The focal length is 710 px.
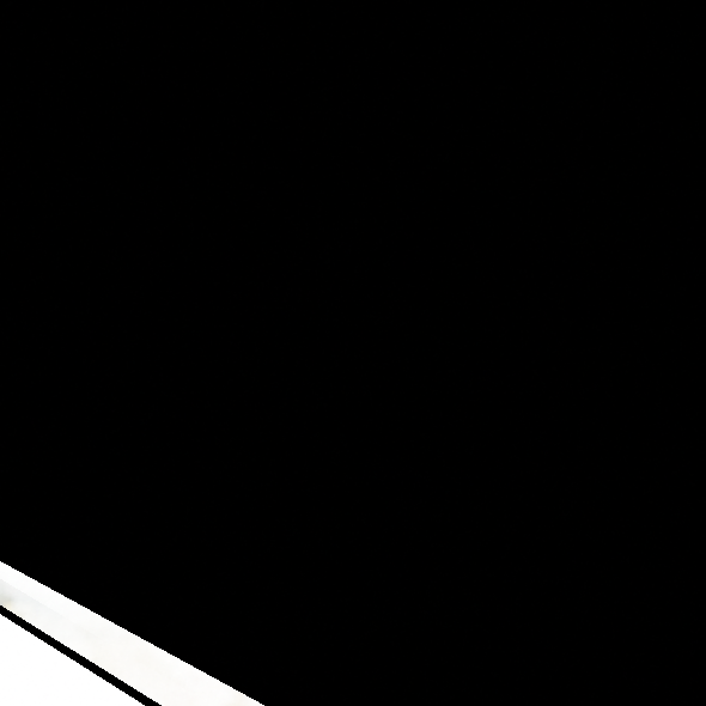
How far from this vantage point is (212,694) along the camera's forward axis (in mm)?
1299

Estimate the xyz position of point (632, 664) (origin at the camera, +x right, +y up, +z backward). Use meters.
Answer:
(0.312, -0.348, -0.795)

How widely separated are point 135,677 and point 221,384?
738mm

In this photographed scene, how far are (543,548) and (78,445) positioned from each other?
782 millimetres

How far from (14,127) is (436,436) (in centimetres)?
65.3

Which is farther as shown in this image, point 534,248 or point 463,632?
point 463,632

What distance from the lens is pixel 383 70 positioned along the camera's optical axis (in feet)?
2.028

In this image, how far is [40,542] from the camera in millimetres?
1439

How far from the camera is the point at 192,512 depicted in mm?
1104

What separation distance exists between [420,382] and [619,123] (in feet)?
1.074

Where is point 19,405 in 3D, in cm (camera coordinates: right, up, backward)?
(-57.4, -8.9, -121.9)

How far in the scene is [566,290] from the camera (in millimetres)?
629

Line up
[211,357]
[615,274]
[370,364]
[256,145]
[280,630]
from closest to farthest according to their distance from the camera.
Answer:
1. [615,274]
2. [256,145]
3. [370,364]
4. [211,357]
5. [280,630]

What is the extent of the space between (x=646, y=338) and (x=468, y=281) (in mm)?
166

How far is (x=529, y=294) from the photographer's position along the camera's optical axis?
0.649 metres

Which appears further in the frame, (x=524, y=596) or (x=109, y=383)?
(x=109, y=383)

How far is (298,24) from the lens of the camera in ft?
2.093

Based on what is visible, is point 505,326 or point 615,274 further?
point 505,326

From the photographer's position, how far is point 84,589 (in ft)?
4.711

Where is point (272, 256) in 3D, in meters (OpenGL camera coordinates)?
(-0.089, 0.107, -0.781)

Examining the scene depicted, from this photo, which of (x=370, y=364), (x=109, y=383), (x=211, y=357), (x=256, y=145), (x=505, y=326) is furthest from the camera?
(x=109, y=383)

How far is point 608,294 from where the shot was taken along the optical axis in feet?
2.007

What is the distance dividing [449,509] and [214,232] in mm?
418
